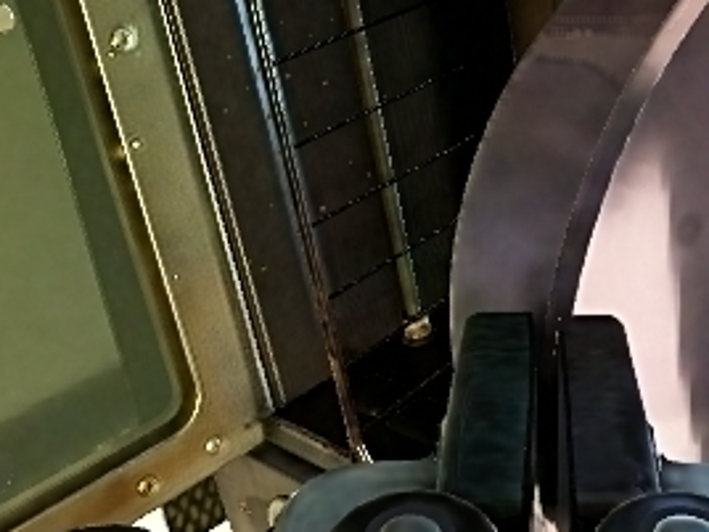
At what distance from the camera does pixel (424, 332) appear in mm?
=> 492 mm.
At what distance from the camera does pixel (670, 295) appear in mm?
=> 168 mm.
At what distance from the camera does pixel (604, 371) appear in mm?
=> 98 mm.
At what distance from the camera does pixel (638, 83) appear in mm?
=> 103 mm.
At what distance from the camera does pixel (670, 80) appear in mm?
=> 156 mm.
